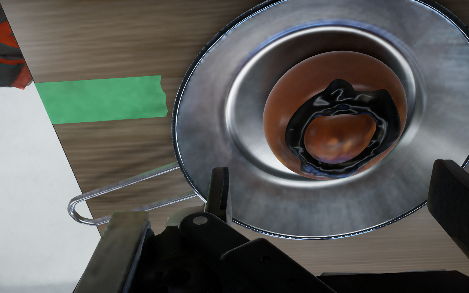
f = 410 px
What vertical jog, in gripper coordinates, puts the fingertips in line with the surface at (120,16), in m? 0.060 meters up
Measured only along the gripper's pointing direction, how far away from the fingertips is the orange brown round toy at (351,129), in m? about 0.007 meters
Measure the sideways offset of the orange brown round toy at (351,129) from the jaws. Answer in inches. 0.4 inches right
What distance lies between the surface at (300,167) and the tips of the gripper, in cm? about 2.0 centimeters
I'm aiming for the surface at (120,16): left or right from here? left
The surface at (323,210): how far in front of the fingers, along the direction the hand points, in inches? about 1.7 inches
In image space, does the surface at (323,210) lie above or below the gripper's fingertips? below
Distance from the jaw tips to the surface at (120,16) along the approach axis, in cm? about 2.7 centimeters
